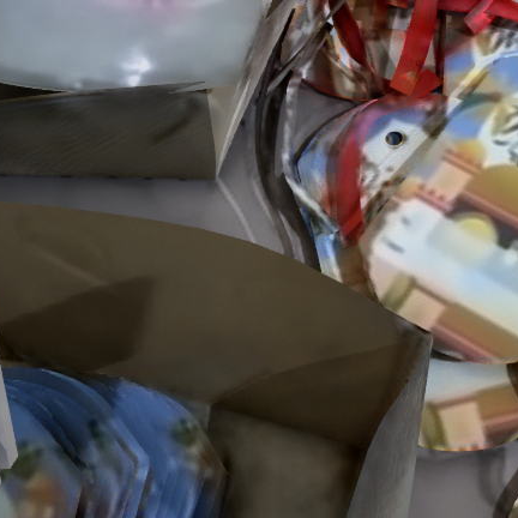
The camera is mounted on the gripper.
> The red ribbon at x=479, y=17: offset from the fingertips, in the hand frame in meters? Roughly is fine. Answer in JSON. Count right and up and forward as positive.
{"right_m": 0.04, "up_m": 0.01, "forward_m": 0.19}
> Along the direction of approach, how far does the surface at x=112, y=172 lie ahead of the tips in meters? Roughly is fine. Answer in JSON.
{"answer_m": 0.16}
> what's the side-to-side gap from the fingers to the blue decorative tag at x=77, y=387
Use meters. Roughly is fine. Answer in JSON. Count right as positive.
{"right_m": -0.06}
